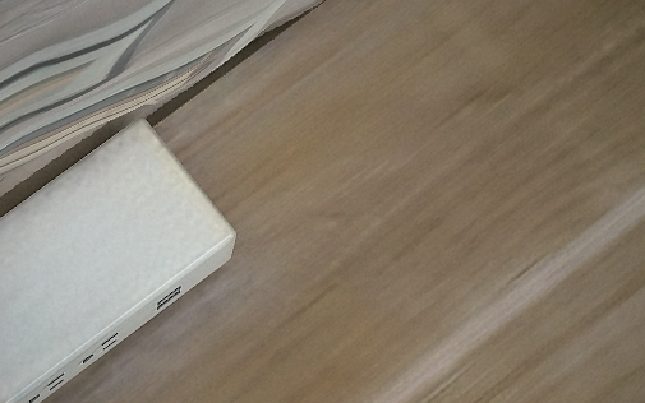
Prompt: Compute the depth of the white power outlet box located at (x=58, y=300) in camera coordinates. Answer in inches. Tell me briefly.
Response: I'd say 38.7 in.

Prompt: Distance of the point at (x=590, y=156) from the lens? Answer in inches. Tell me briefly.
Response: Roughly 42.4 in from the viewpoint.

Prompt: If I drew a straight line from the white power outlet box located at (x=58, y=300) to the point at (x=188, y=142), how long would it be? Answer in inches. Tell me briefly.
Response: I'd say 4.5 in.

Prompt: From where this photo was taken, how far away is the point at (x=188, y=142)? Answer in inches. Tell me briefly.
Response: About 41.6 in.

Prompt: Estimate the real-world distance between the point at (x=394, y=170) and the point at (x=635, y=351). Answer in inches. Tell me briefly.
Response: Roughly 5.6 in in a straight line.

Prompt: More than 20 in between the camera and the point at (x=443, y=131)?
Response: Yes

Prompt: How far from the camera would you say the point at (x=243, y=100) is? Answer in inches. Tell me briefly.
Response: Roughly 41.9 in from the viewpoint.

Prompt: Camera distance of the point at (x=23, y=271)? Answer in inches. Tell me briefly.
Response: The point at (x=23, y=271) sits about 38.7 in away.

